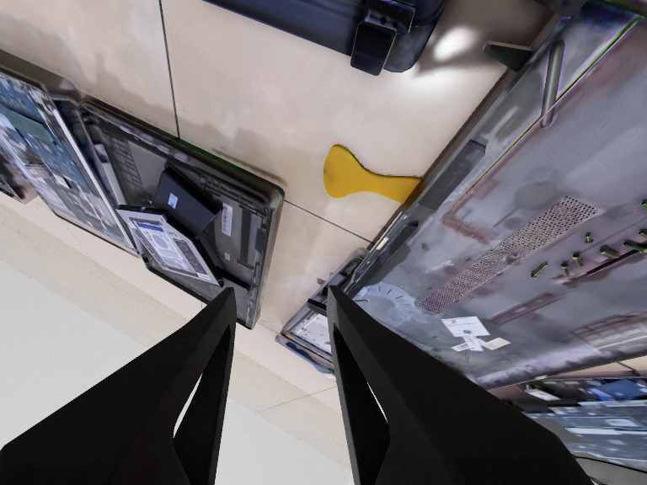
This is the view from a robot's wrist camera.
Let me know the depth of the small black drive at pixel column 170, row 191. 282 millimetres.
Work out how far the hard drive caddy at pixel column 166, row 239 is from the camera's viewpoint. 345 millimetres.
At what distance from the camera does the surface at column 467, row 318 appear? 306 millimetres.
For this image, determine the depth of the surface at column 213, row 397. 85 millimetres.
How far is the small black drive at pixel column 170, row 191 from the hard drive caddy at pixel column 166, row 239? 93 millimetres.
